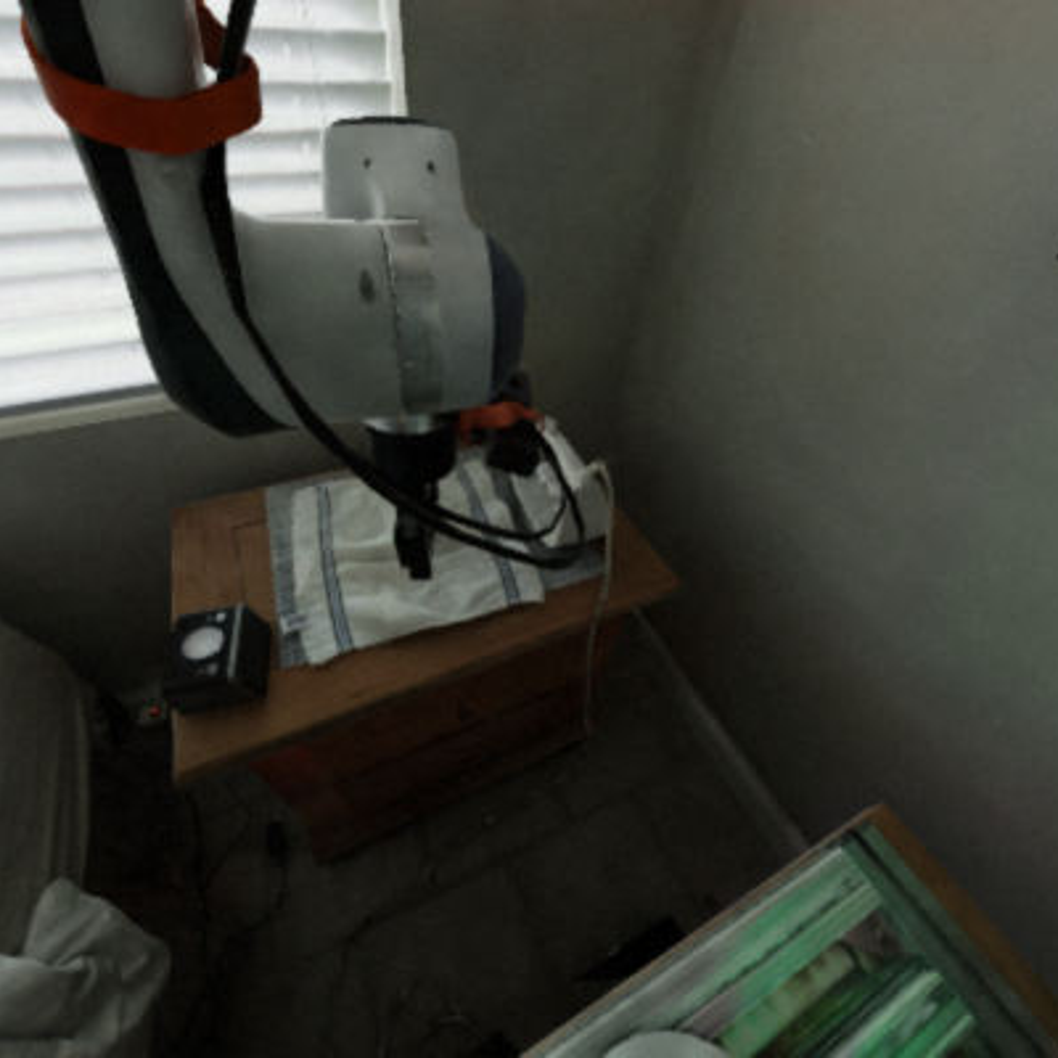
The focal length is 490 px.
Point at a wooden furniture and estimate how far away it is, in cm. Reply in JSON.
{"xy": [458, 744], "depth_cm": 87.0}
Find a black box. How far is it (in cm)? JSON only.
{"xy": [204, 678], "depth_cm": 50.2}
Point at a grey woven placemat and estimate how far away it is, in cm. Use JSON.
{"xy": [284, 556], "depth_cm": 69.6}
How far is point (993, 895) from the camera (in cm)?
68.2
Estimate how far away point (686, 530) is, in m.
1.076
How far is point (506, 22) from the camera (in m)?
0.586
